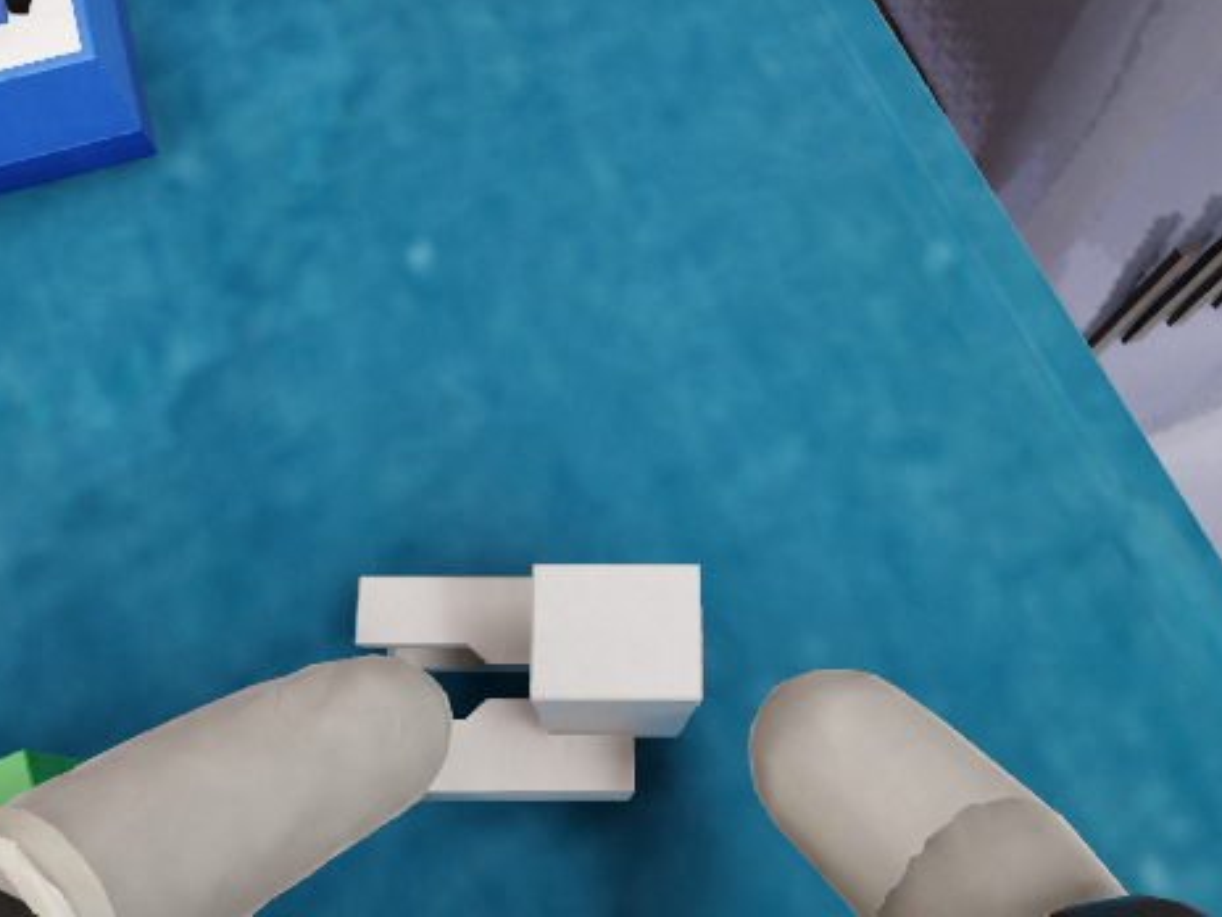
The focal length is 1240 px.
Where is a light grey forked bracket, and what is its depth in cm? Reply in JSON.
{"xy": [609, 652], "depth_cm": 12.7}
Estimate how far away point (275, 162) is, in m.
0.226
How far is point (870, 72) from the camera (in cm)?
23.3
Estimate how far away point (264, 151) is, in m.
0.227
